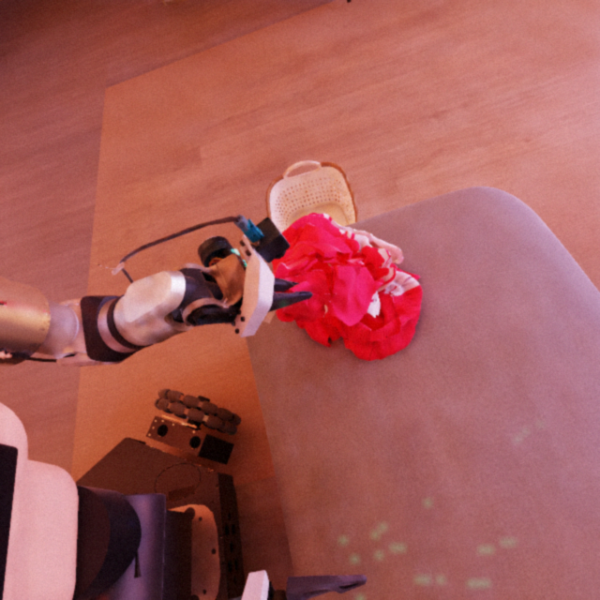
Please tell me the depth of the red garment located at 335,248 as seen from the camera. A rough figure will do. 0.6 meters
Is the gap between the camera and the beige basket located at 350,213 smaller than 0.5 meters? no
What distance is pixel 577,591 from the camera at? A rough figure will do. 0.4 meters
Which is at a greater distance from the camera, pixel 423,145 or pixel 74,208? pixel 74,208
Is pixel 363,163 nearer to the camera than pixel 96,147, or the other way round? pixel 363,163
